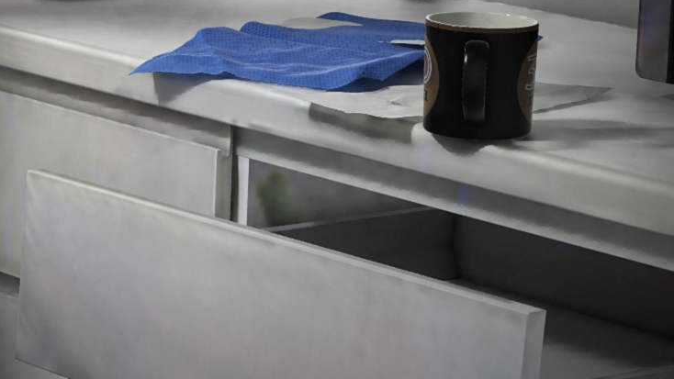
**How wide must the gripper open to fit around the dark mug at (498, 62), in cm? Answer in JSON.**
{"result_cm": 9}

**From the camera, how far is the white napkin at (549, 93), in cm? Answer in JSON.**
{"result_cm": 261}

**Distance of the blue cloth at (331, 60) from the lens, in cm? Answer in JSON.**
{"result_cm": 273}

